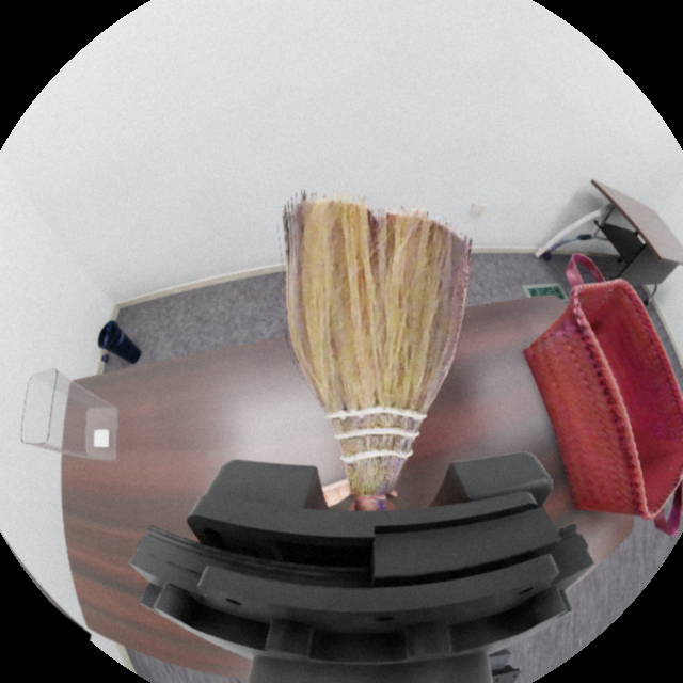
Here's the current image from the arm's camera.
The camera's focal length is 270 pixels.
How far does the clear bin near 63,411 sit to either side of the jaws (cm)? left 43.5 cm
tcp to the clear bin near 63,411 along the approach axis, how far
Use cm. approx. 6.2 cm
